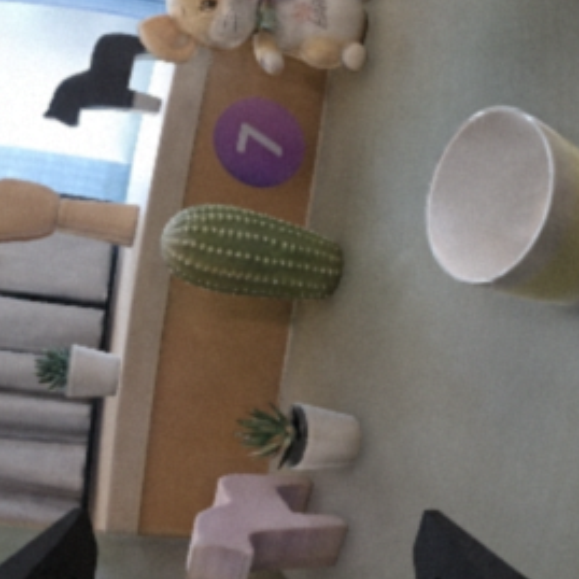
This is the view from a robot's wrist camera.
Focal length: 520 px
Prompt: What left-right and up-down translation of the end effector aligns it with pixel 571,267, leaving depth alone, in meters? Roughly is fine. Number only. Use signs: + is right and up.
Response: 0.15, 0.02

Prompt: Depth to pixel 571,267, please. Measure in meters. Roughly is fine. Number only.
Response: 0.21

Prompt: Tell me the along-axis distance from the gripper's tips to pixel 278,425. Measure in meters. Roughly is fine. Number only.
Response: 0.30

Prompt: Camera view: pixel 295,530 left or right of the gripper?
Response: right

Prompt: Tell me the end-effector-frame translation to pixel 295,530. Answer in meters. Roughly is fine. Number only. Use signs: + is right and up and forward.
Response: 0.04, -0.25, 0.24

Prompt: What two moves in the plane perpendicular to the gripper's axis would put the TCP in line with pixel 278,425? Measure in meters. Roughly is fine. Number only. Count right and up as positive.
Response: 0.02, -0.18

